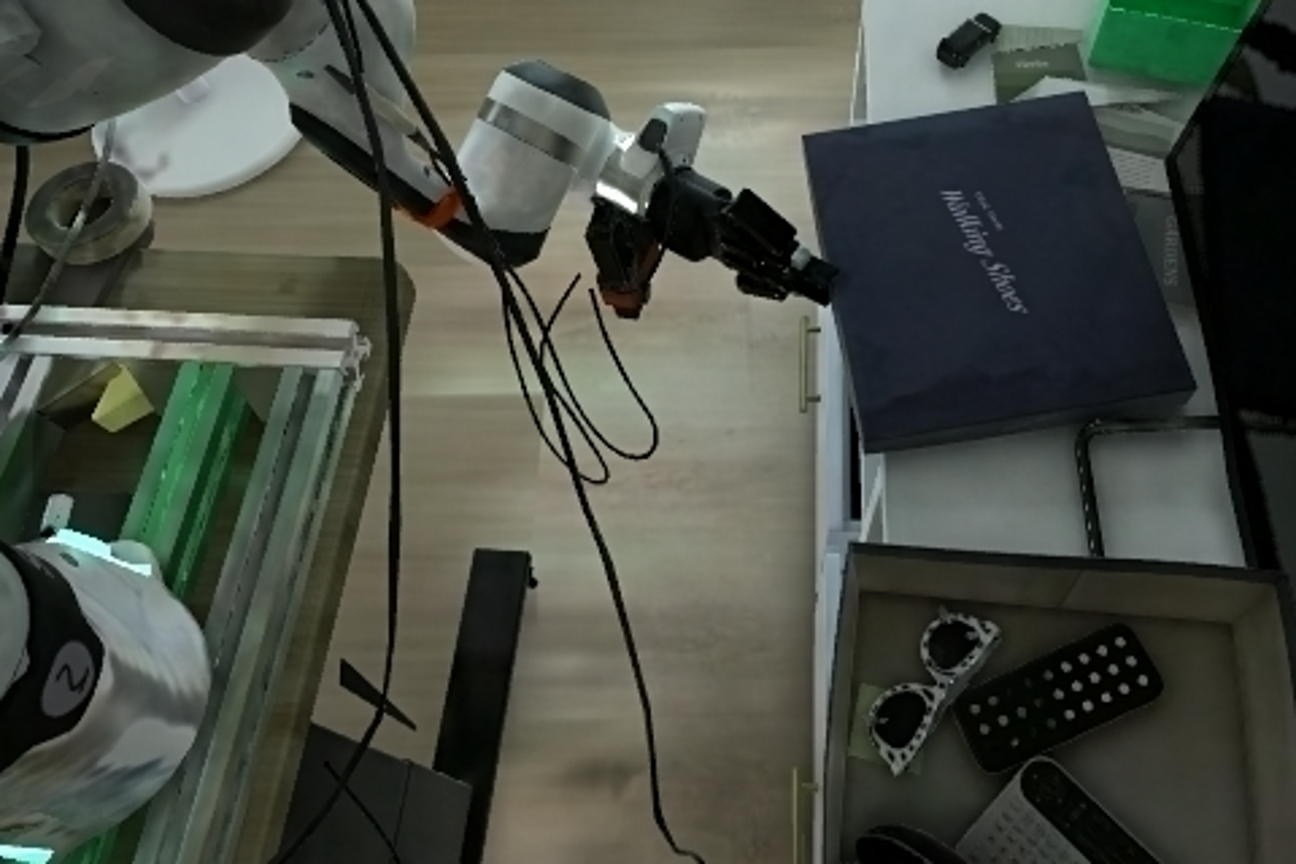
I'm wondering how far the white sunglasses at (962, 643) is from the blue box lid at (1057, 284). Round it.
31cm
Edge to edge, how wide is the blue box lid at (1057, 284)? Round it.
27cm
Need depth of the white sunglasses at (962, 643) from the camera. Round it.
71cm
